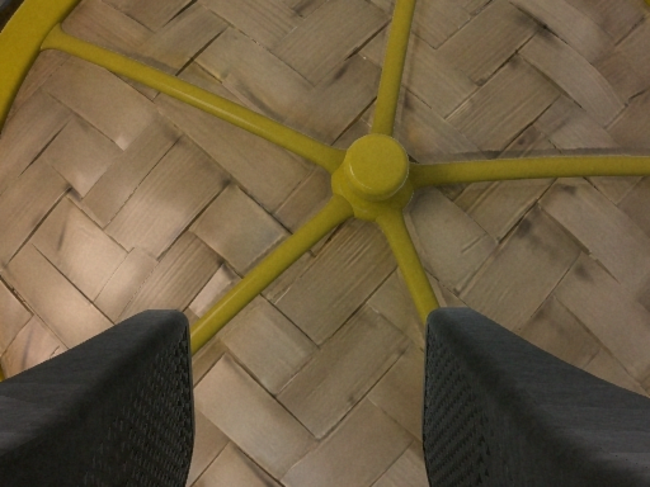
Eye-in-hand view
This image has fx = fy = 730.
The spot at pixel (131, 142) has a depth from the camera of 6.9 inches.
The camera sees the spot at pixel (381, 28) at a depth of 7.0 inches.
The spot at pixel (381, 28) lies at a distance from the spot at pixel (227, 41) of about 1.5 inches.
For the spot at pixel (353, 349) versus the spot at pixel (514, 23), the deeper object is the spot at pixel (514, 23).
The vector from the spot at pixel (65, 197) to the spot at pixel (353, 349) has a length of 3.1 inches.
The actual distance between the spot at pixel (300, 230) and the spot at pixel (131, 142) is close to 1.9 inches.
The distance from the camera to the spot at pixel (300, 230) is 6.3 inches.
